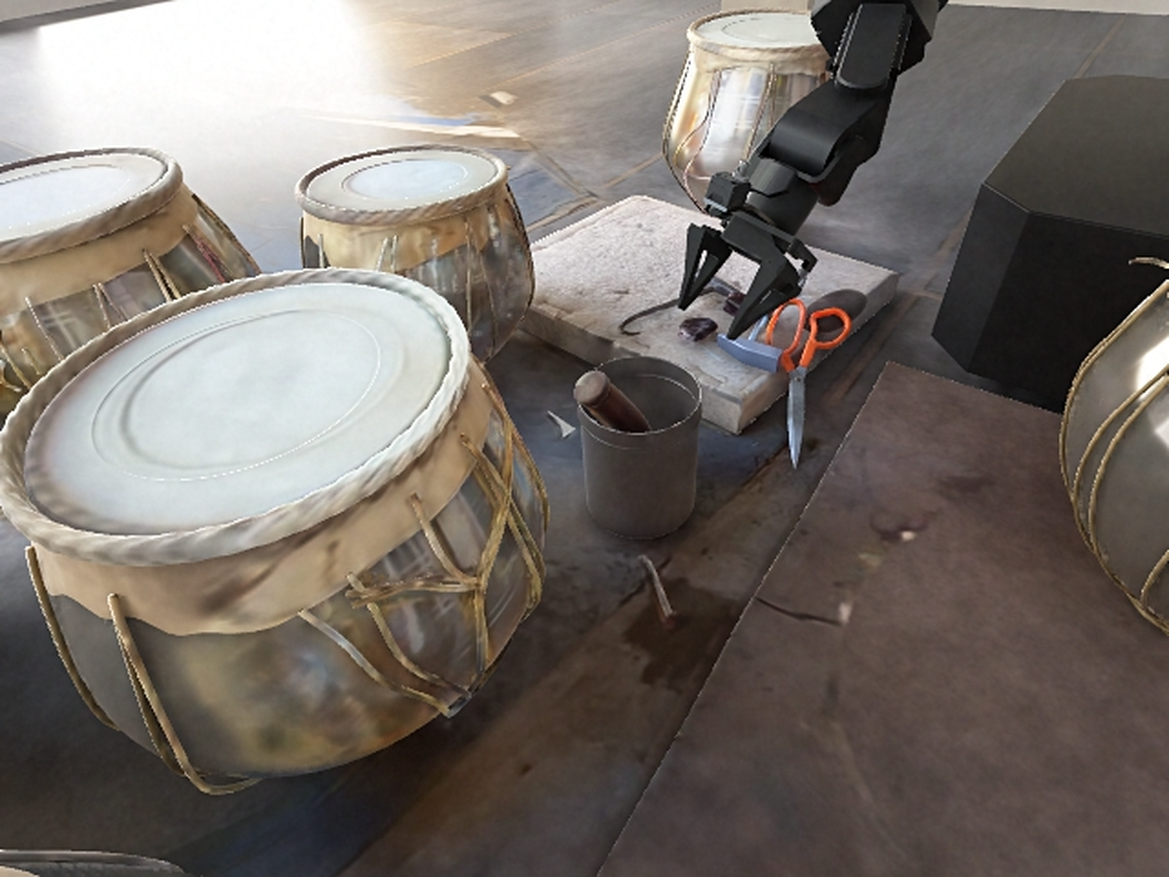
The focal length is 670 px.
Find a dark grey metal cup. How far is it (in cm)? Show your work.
Location: (623, 474)
Opposite edges: (640, 356), (640, 538)
Size in pixels = 538 - 356 = 182 px
Actual size ≈ 19.1 cm
Distance = focal length × actual size / size in pixels = 670 × 19.1 / 182 = 70.3 cm
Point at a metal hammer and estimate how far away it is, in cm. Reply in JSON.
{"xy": [753, 351], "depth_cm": 82.1}
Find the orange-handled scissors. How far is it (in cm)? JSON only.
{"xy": [797, 373], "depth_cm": 82.4}
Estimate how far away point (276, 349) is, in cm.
45.6
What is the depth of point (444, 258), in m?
0.744
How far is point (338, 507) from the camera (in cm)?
34.7
